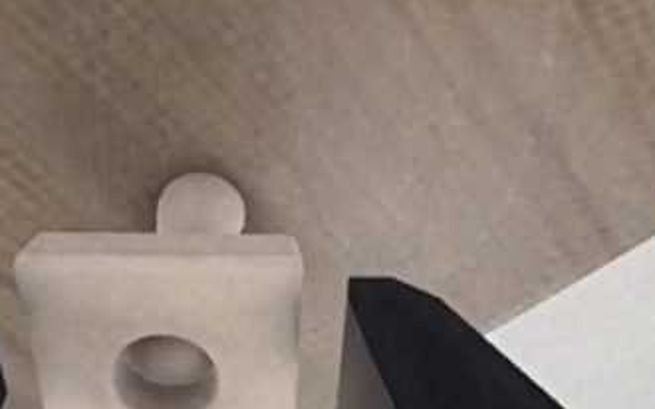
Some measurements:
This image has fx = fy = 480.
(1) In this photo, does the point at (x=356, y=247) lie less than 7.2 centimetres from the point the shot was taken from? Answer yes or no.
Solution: no
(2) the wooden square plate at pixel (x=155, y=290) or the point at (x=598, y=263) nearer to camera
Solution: The wooden square plate at pixel (x=155, y=290) is nearer.
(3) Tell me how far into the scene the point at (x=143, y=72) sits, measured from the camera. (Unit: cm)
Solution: About 11.4 centimetres from the camera.
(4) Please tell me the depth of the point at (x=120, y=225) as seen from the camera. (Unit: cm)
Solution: The point at (x=120, y=225) sits about 13.0 centimetres away.
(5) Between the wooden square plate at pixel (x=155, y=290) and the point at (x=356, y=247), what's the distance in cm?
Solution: About 8.5 centimetres.
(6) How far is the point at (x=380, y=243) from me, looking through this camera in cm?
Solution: Roughly 14.5 centimetres.
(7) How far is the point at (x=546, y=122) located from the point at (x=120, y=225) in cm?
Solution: Straight line: 11.8 centimetres.
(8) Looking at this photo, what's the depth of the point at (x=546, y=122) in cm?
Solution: The depth is 13.7 centimetres.
